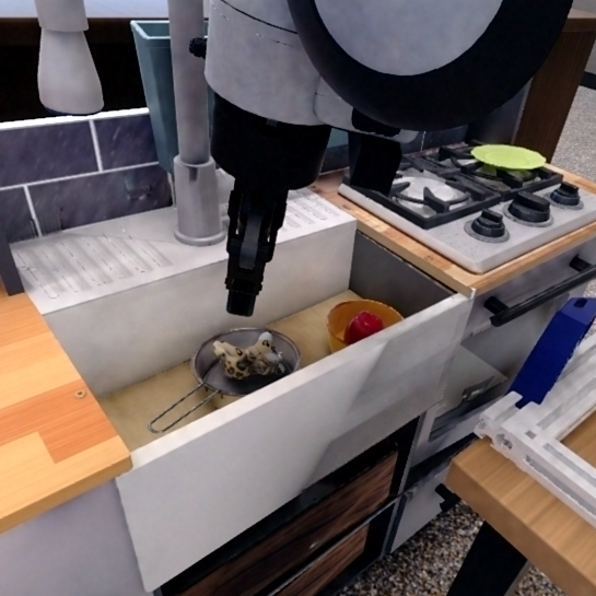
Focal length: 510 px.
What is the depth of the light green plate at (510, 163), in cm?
62.7
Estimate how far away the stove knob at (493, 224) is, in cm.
51.0
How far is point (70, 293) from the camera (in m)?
0.405
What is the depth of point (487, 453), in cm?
32.8
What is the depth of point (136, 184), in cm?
49.4
